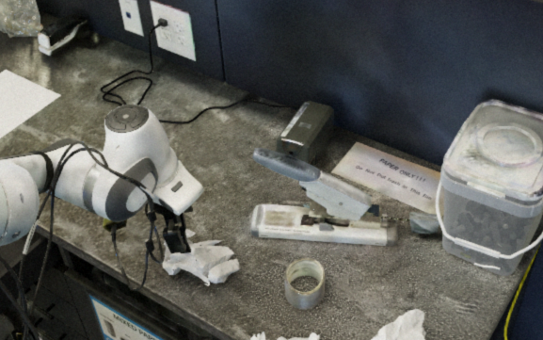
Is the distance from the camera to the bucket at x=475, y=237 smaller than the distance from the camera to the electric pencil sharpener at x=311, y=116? yes
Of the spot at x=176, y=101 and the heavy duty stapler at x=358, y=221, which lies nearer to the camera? the heavy duty stapler at x=358, y=221
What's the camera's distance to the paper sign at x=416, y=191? 1.64 m
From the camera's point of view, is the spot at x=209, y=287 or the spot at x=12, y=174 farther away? the spot at x=209, y=287
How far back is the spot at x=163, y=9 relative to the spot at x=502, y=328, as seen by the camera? 0.29 m
